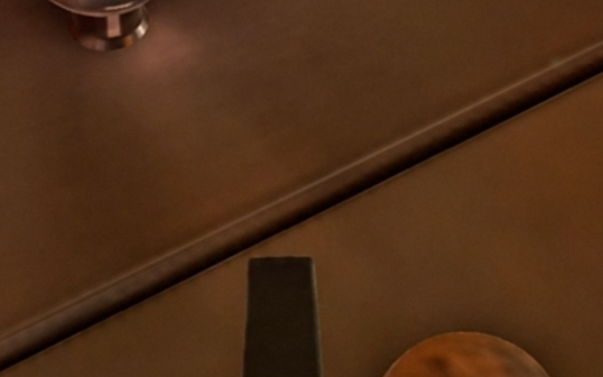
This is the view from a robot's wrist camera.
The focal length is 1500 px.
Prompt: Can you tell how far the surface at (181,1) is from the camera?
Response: 26.7 centimeters

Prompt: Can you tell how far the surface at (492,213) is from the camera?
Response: 24.2 centimeters

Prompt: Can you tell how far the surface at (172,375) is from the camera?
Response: 22.1 centimeters

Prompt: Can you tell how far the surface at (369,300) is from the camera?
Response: 23.1 centimeters

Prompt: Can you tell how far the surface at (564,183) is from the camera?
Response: 24.6 centimeters

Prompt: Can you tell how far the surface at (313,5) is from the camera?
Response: 26.7 centimeters

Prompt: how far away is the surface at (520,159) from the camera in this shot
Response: 24.9 centimeters

